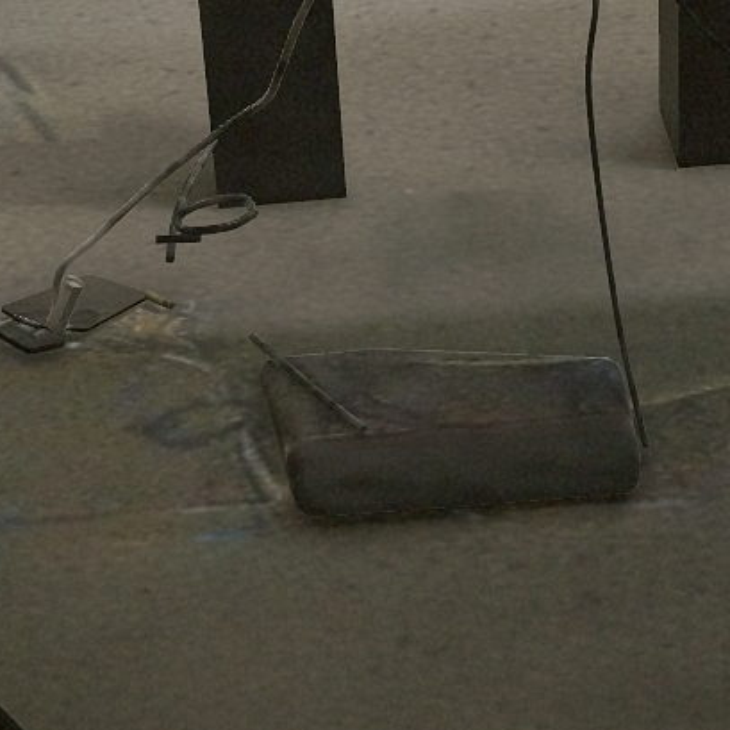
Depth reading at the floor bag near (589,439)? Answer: 272 cm
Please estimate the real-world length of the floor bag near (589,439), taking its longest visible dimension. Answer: 33 cm
